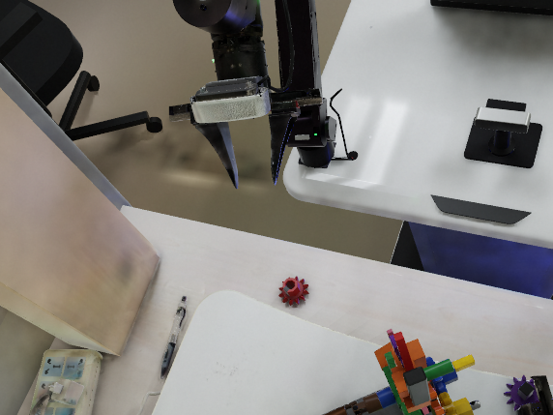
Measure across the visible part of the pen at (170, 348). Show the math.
Physical size ≈ 14.4 cm
Edges: (162, 379), (186, 296)
Size in the image = √((186 − 162)² + (379 − 296)²) = 86 px
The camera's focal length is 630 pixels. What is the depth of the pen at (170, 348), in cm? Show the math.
Depth = focal length × physical size / size in the image = 630 × 14.4 / 86 = 105.5 cm
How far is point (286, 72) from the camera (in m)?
0.927
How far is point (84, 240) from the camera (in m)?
0.901
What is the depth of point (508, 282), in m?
1.427
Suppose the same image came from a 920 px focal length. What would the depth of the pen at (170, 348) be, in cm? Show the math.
Depth = focal length × physical size / size in the image = 920 × 14.4 / 86 = 154.0 cm
